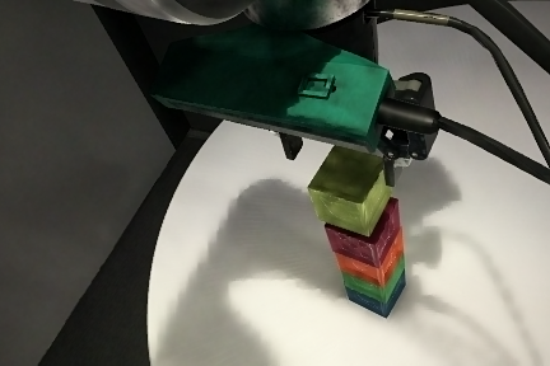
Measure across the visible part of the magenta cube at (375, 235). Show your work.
Real size ≈ 7.2 cm
Edges: (335, 252), (400, 226)
Size in the image = √((400 - 335)² + (252 - 226)²) = 70 px
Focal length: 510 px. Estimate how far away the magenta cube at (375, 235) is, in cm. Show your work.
Distance from the camera = focal length · real size / size in the image = 510 · 7.2 / 70 = 52.5 cm
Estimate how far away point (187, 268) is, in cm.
75.7
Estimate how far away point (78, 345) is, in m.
1.57
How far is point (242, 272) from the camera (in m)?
0.73
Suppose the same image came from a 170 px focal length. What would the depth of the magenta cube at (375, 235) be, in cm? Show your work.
Distance from the camera = focal length · real size / size in the image = 170 · 7.2 / 70 = 17.5 cm
